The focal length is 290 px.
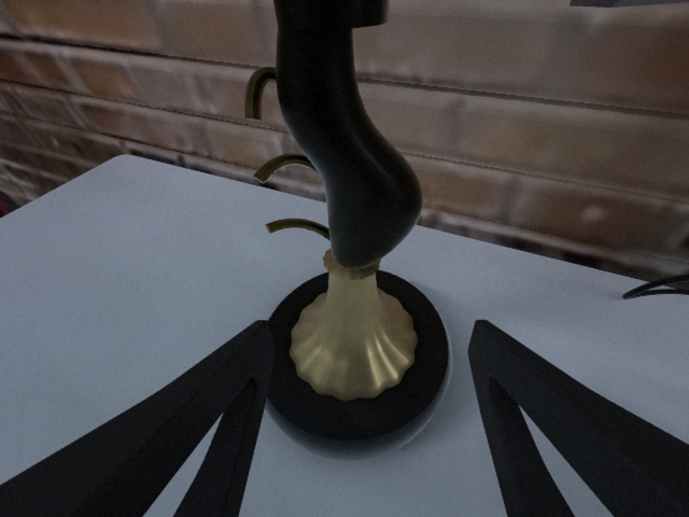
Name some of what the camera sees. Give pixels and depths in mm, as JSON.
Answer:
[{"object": "table lamp", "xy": [357, 322], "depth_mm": 163}]

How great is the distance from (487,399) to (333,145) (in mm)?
86

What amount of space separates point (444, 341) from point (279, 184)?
0.294 m

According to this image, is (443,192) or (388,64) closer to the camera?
(388,64)

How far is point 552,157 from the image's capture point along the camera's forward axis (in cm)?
22.8

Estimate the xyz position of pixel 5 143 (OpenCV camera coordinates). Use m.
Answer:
(-0.692, -0.238, 0.658)

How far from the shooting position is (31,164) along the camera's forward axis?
67.6 centimetres

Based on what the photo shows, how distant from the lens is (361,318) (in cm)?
16.1

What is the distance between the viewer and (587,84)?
18.8 cm

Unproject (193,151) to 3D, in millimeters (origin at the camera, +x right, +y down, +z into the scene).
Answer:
(-203, -147, 416)

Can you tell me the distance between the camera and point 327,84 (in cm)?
8.4

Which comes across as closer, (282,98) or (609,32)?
(282,98)

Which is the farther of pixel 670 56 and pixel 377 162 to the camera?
pixel 670 56

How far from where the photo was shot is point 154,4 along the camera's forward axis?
11.38 inches

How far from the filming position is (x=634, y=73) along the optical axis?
6.87 inches

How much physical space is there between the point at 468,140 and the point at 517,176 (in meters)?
0.057

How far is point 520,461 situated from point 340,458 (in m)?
0.135

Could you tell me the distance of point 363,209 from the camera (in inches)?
4.36
